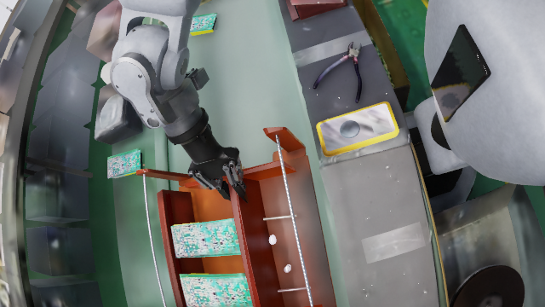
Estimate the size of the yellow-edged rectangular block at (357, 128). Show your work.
Actual size: about 17.2 cm
Edges: (320, 141), (394, 117)
Size in pixels = sqrt((394 - 320)^2 + (141 - 117)^2) = 78 px
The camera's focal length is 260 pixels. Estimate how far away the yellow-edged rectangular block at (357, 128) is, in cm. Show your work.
Depth = focal length * actual size / size in pixels = 260 * 17.2 / 78 = 57.3 cm
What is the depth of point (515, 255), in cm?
58.9
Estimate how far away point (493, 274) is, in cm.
50.5
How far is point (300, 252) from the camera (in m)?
0.370
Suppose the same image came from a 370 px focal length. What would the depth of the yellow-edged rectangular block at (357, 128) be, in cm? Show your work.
Depth = focal length * actual size / size in pixels = 370 * 17.2 / 78 = 81.6 cm
